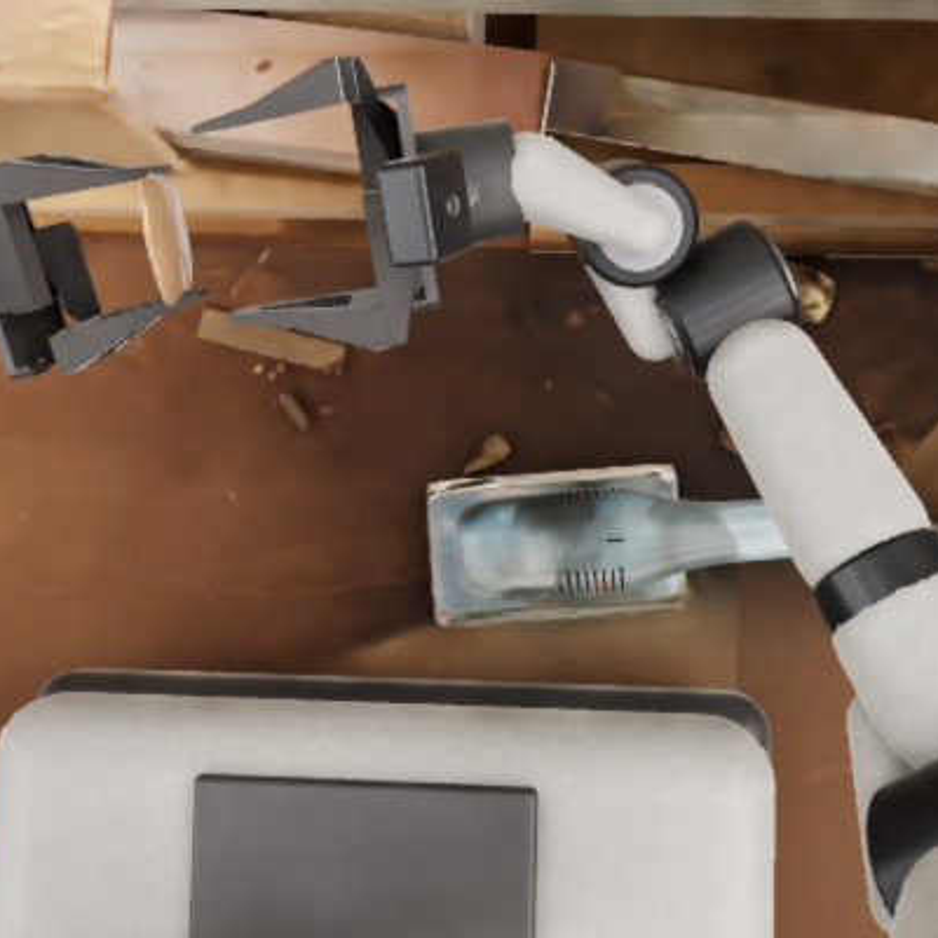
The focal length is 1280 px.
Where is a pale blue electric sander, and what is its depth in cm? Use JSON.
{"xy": [655, 538], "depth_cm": 78.7}
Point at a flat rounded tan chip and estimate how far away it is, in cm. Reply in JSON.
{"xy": [160, 209], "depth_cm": 59.7}
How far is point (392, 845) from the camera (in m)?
0.726
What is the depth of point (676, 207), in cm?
59.0
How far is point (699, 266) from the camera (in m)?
0.607
